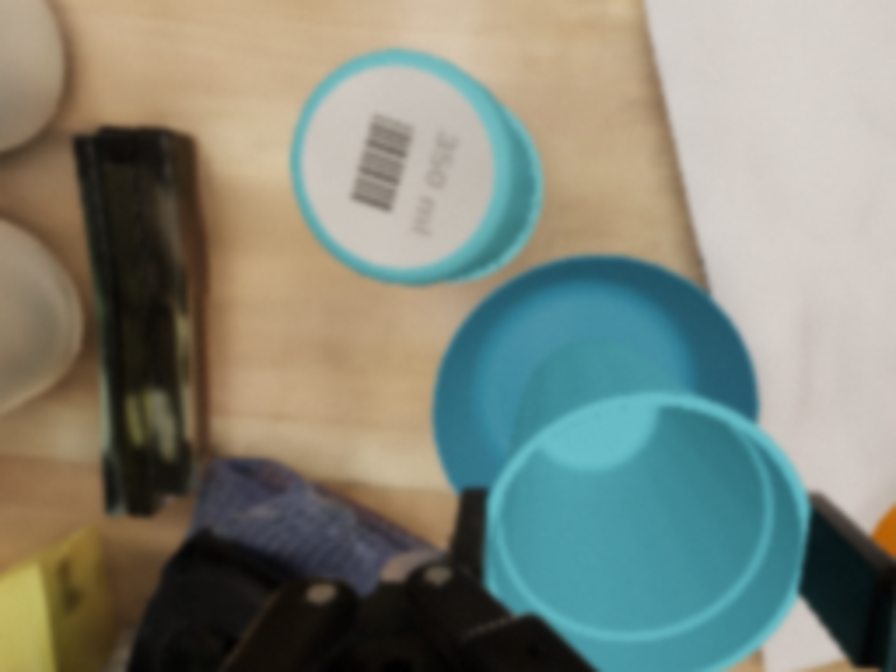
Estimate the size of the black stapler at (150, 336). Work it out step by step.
Real size ≈ 15.1 cm
Edges: (136, 126), (163, 507)
Size in the image = √((163 − 136)² + (507 − 126)²) = 382 px
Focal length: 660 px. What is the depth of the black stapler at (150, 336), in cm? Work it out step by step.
Depth = focal length × real size ÷ size in the image = 660 × 15.1 ÷ 382 = 26.1 cm
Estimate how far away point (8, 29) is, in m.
0.225
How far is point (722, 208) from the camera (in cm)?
25.5
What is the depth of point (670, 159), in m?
0.263
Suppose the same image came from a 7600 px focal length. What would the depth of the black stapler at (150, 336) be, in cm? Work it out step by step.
Depth = focal length × real size ÷ size in the image = 7600 × 15.1 ÷ 382 = 300.4 cm
